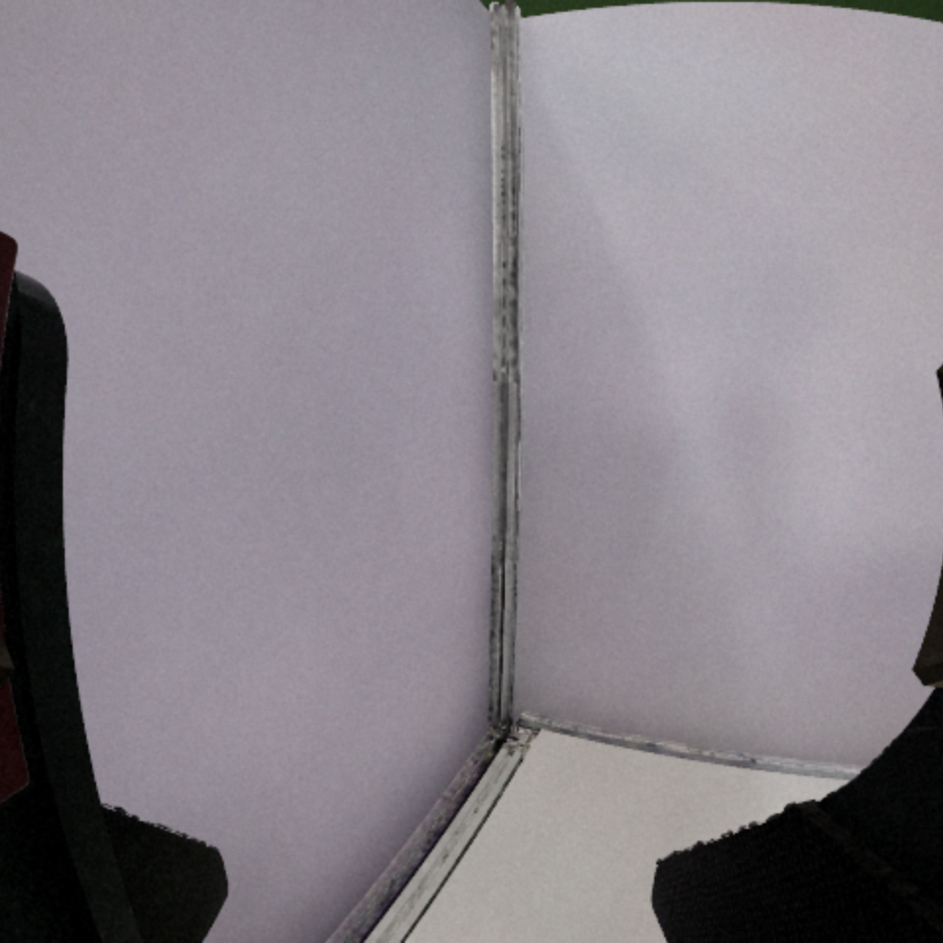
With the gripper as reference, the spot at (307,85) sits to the left.
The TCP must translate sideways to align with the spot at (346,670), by 0.090 m left.
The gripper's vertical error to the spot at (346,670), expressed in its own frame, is 0.079 m down.
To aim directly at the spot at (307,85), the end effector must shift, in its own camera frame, up.
